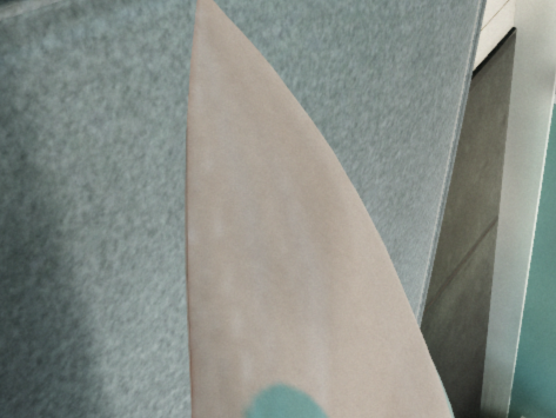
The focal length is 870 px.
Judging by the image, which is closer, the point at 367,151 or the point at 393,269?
the point at 393,269

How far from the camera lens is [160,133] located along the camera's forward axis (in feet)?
1.008

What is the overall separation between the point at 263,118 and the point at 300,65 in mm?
246

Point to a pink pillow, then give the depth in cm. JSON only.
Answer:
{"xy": [266, 277], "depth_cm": 10.9}

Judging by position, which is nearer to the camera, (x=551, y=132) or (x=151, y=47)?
(x=151, y=47)

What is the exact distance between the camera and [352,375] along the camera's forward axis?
0.111m

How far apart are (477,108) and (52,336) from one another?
142.4 centimetres

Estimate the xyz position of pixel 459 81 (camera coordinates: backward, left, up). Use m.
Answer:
(-0.518, -0.108, 0.076)

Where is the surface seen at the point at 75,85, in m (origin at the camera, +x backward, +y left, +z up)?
(-0.270, 0.063, 0.039)

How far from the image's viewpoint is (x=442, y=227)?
5.707 feet

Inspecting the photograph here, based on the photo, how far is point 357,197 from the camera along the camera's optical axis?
13.4cm

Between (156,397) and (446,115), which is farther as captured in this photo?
(446,115)

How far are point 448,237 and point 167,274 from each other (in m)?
1.502

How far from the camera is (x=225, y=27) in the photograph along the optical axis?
0.128 metres

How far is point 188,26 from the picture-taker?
0.302 meters

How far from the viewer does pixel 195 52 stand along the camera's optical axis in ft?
0.399

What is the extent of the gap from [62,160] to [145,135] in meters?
0.036

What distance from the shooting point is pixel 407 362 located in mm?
123
